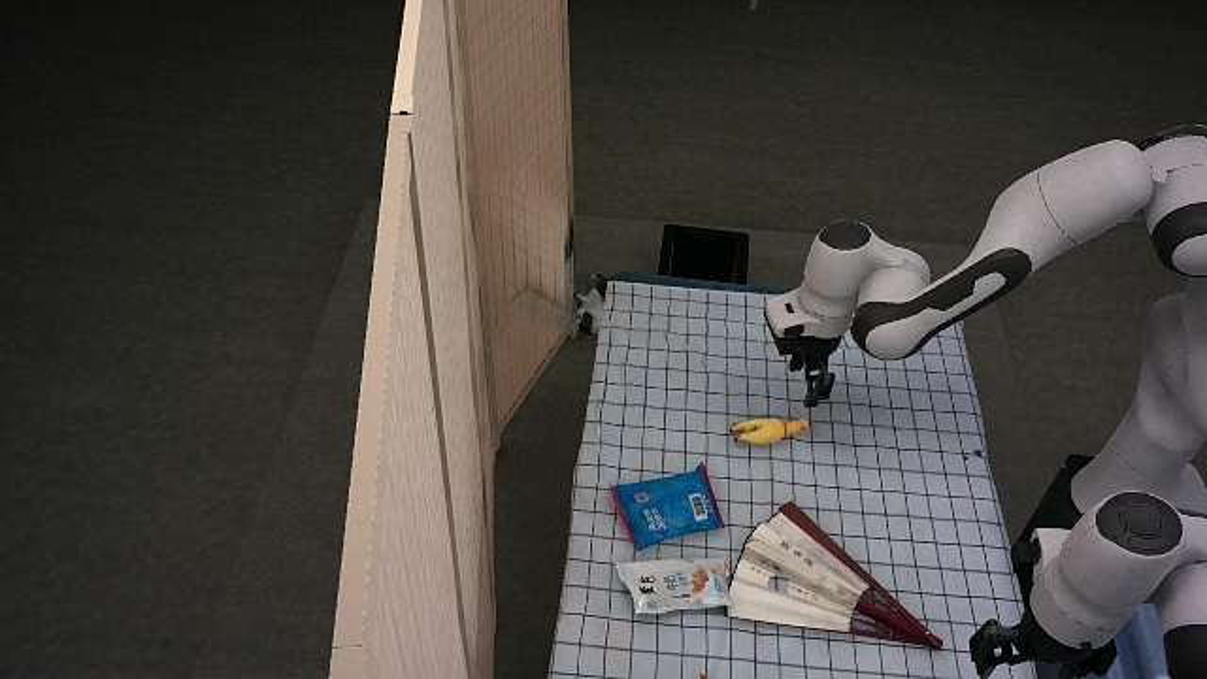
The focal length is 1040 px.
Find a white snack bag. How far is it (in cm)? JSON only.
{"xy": [711, 587], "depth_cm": 157.0}
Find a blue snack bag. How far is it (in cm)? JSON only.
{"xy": [691, 512], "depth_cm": 166.9}
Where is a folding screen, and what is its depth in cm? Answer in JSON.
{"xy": [453, 170], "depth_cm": 135.5}
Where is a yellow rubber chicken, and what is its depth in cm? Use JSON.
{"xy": [770, 432], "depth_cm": 179.1}
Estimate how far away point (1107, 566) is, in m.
0.962
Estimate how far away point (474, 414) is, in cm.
176.7
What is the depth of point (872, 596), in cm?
159.6
